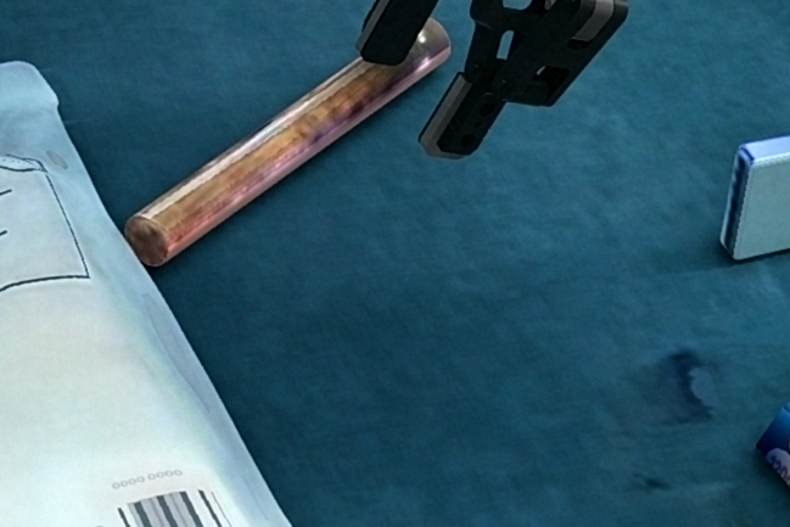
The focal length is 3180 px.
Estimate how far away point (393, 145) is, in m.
1.44
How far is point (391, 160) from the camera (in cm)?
143.3
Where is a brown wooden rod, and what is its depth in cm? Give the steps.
Pixel: (359, 79)
Opposite edges: (272, 118), (304, 162)
Apparent size = √((304 − 272)² + (162 − 118)²) = 54 px
True size ≈ 2.4 cm
Distance from the camera = focal length × true size / apparent size = 3180 × 2.4 / 54 = 141.3 cm
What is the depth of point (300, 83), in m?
1.46
